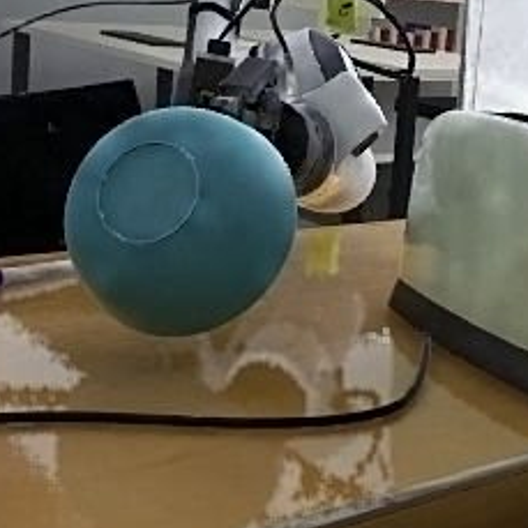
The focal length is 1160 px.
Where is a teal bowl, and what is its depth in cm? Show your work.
Location: (206, 199)
Edges: (97, 303), (263, 136)
Size in pixels = √((263 - 97)² + (303 - 136)²) = 235 px
Real size ≈ 16.3 cm
Depth = focal length · real size / size in pixels = 1160 · 16.3 / 235 = 80.5 cm
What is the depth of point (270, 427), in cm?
70.5
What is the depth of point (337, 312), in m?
0.954
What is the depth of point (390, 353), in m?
0.864
